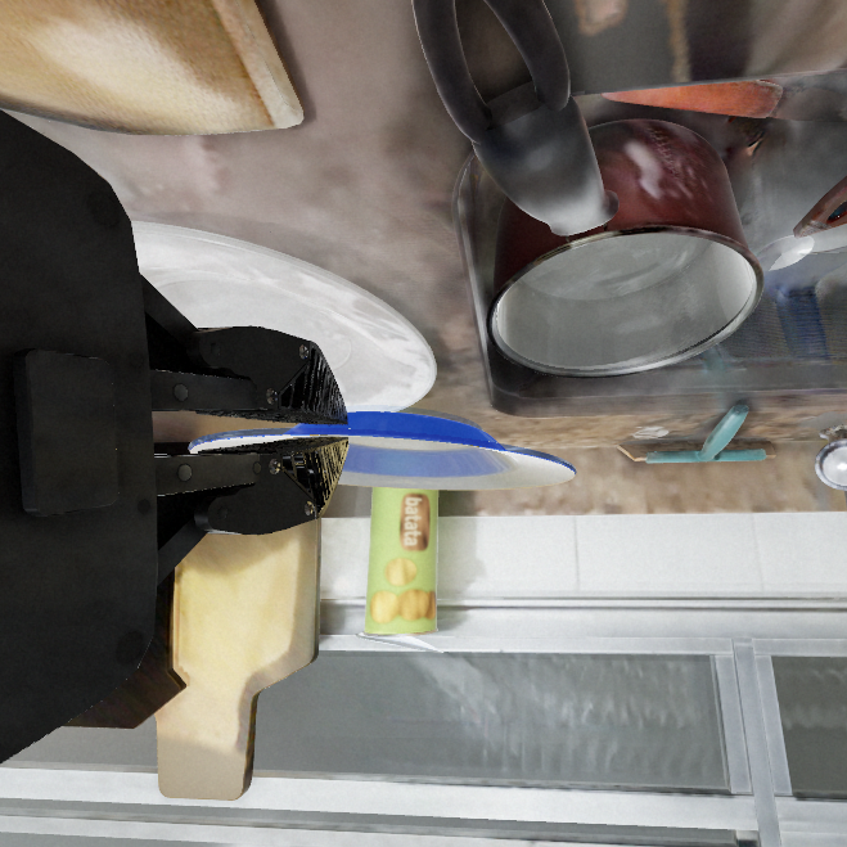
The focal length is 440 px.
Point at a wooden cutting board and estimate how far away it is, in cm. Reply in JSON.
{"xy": [234, 597], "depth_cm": 49.7}
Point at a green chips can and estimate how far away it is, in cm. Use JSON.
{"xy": [397, 528], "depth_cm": 45.4}
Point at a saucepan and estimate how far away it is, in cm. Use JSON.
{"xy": [630, 291], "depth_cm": 42.1}
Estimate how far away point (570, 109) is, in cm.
12.6
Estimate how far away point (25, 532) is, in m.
0.055
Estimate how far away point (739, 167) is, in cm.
31.5
